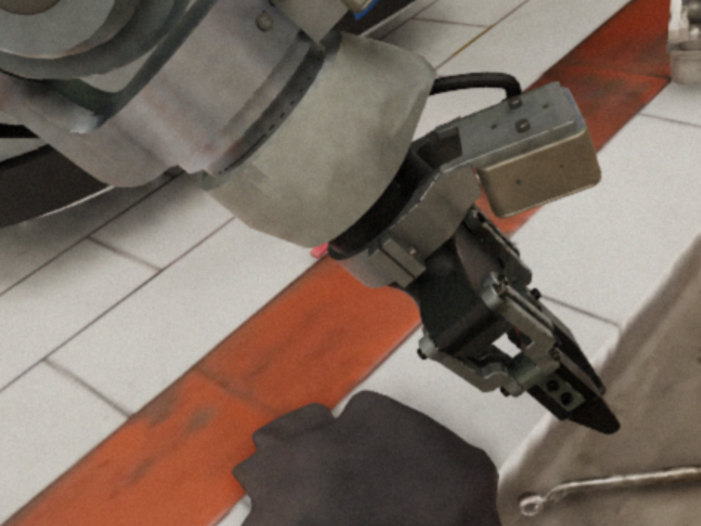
Q1. camera to the spot at pixel 181,445 distance pls
I need it in millimetres.
A1. 465 millimetres.

Q2. camera to the silver double ring spanner near 655,476 distance pls
I need it in millimetres.
A2. 411 millimetres.

Q3. camera to the spot at pixel 61,458 distance pls
I need it in millimetres.
A3. 481 millimetres.

Q4. camera to the spot at pixel 424,309 distance pls
I need it in millimetres.
A4. 309 millimetres.

